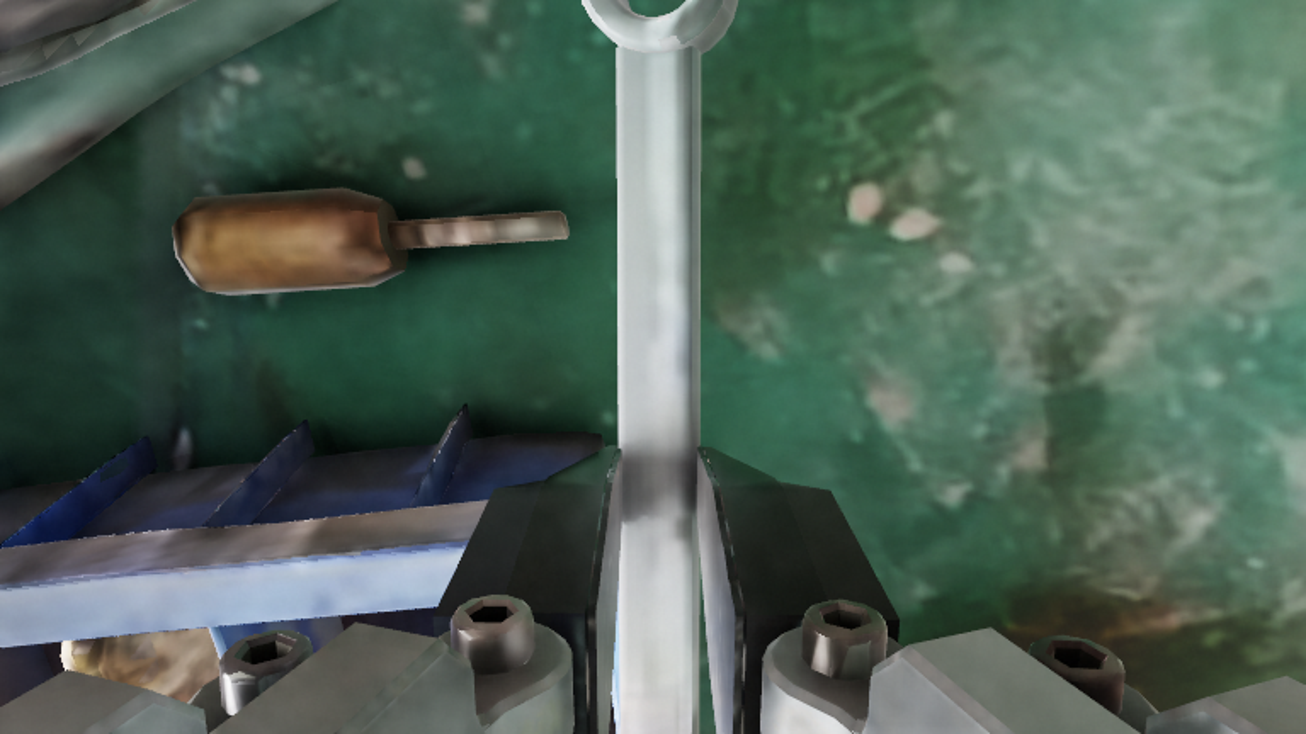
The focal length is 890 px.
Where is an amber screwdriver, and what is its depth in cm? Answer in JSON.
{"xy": [310, 252], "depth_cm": 24.5}
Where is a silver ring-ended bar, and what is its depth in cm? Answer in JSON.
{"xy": [667, 354], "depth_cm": 11.6}
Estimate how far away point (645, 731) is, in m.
0.123
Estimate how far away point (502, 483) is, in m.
0.255
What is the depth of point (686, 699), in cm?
12.2
